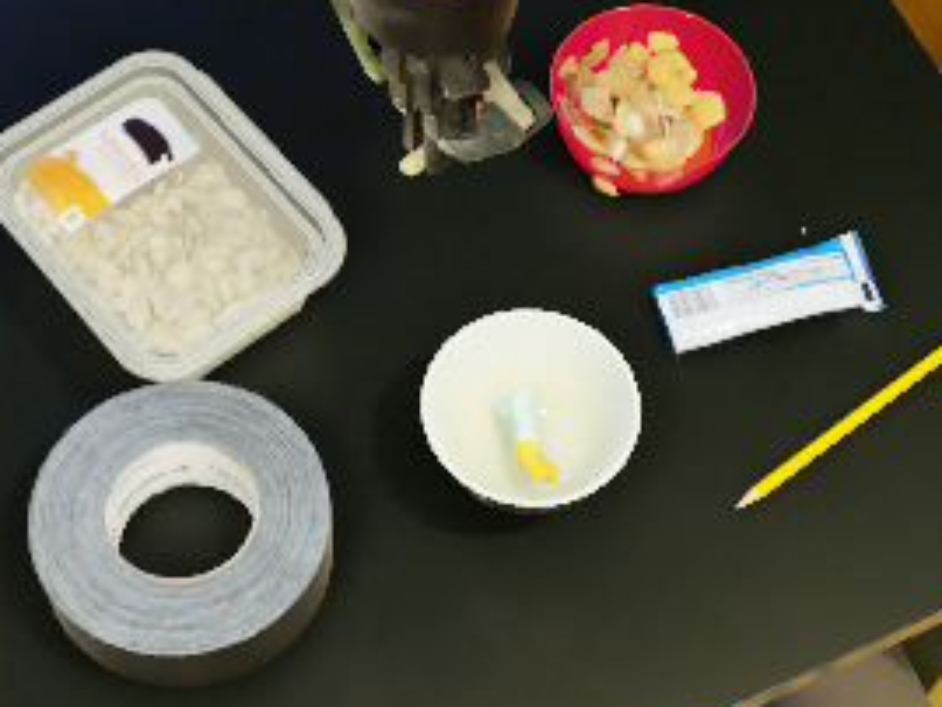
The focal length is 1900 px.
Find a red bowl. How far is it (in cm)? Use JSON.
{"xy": [719, 57], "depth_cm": 114.2}
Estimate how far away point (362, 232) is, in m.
1.114
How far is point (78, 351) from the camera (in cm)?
107.3
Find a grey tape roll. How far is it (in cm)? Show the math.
Location: (110, 449)
Opposite edges: (180, 381), (180, 686)
Span in pixels = 686 − 381 = 305 px
Actual span ≈ 16.1 cm
Distance from the camera = focal length × actual span ÷ span in pixels = 1900 × 16.1 ÷ 305 = 100.3 cm
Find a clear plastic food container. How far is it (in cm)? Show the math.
Location: (190, 190)
Opposite edges: (63, 293), (258, 129)
Span in pixels = √((258 − 63)² + (293 − 129)²) = 255 px
Actual span ≈ 14.7 cm
Distance from the camera = focal length × actual span ÷ span in pixels = 1900 × 14.7 ÷ 255 = 109.5 cm
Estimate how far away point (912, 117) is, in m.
1.161
